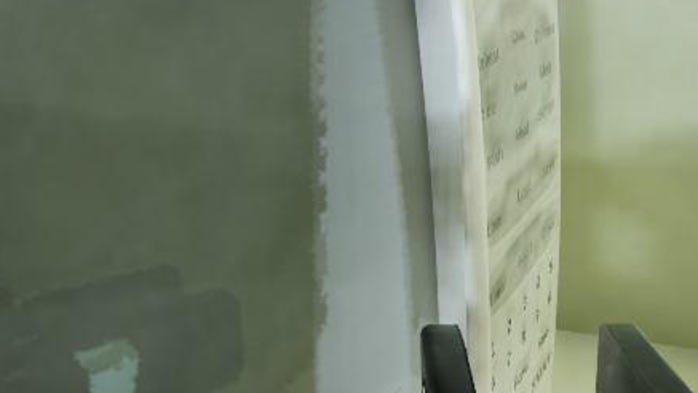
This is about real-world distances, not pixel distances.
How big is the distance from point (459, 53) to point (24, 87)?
102 millimetres

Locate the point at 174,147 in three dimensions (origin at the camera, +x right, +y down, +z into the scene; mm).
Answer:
(-27, -8, 131)

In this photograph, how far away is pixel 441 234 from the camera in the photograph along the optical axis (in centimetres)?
22.2

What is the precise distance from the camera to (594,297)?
0.456 metres

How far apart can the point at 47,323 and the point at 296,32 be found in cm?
7.4

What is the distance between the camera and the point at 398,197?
0.663 feet

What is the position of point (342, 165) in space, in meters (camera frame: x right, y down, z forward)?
(-0.001, -0.007, 0.177)

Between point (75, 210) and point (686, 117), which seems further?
point (686, 117)

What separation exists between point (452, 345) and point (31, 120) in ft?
0.271

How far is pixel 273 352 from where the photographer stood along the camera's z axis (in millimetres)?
159

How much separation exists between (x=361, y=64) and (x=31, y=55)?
88 millimetres

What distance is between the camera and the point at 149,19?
124 millimetres

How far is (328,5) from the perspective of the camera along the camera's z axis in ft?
0.555

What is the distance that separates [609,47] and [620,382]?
28.7 centimetres

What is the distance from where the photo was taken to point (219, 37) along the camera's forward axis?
0.139 meters

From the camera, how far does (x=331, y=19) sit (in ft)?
0.559

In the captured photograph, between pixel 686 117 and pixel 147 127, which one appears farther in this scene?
pixel 686 117

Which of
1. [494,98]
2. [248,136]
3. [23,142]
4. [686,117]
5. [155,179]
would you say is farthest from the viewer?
[686,117]

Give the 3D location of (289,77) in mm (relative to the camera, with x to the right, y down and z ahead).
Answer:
(-11, -23, 158)

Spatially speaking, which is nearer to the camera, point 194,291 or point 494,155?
point 194,291

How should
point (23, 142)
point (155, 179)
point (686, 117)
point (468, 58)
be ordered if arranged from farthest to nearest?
1. point (686, 117)
2. point (468, 58)
3. point (155, 179)
4. point (23, 142)

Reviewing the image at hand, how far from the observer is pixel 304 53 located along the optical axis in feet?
0.531

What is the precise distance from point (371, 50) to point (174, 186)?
7.1cm
